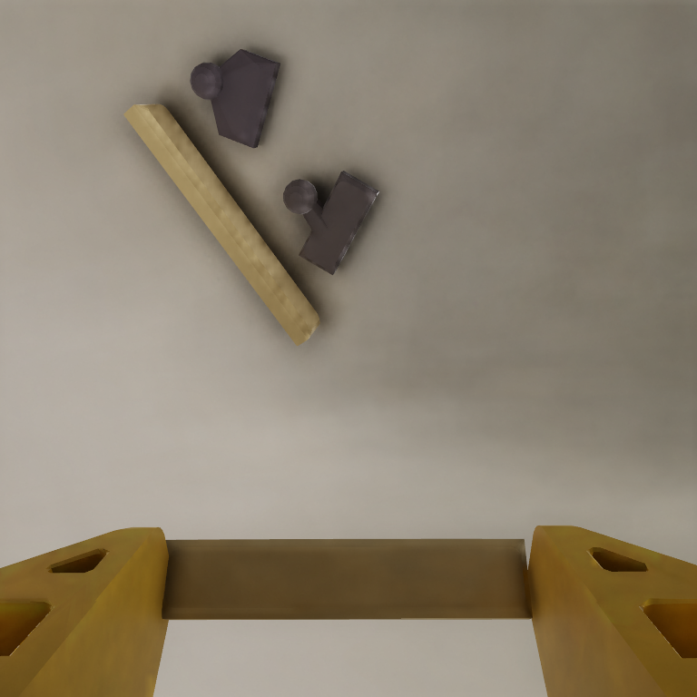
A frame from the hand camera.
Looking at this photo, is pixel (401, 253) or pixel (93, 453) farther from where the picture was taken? pixel (93, 453)
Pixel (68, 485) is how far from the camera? approximately 0.168m
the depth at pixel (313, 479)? approximately 0.153m
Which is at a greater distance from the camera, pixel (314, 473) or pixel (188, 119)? pixel (314, 473)
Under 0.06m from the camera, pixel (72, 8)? no
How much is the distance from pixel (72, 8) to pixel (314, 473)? approximately 0.105m
